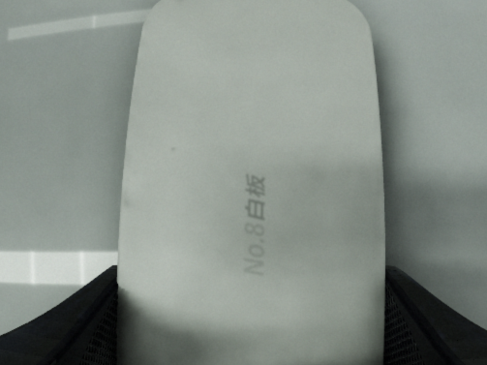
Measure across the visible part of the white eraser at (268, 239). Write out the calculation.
Physical span ≈ 5.9 cm
Endpoints: (118, 239), (385, 239)
Span in pixels = 385 − 118 = 267 px
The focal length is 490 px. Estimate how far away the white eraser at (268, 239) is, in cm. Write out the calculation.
Depth = focal length × physical span ÷ span in pixels = 490 × 5.9 ÷ 267 = 10.8 cm
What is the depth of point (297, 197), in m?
0.105
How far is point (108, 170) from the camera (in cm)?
13.9
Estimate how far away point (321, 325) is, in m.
0.099
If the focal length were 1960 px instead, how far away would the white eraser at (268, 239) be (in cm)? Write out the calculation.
Depth = focal length × physical span ÷ span in pixels = 1960 × 5.9 ÷ 267 = 43.3 cm
